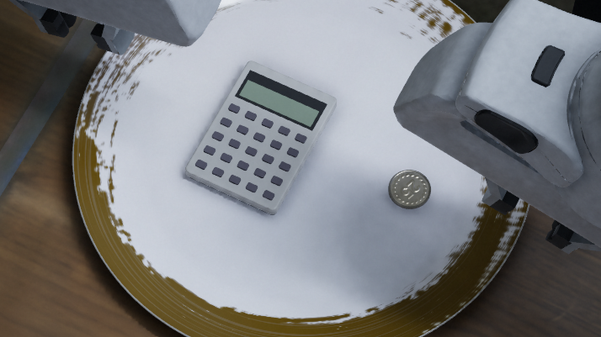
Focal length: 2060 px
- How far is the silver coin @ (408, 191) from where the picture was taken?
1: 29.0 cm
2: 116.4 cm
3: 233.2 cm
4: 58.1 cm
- 2: 116.4 cm
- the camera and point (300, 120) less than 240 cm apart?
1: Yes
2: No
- 1: Yes
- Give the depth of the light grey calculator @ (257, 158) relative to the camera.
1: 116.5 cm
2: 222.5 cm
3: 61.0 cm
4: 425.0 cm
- 1: 116.5 cm
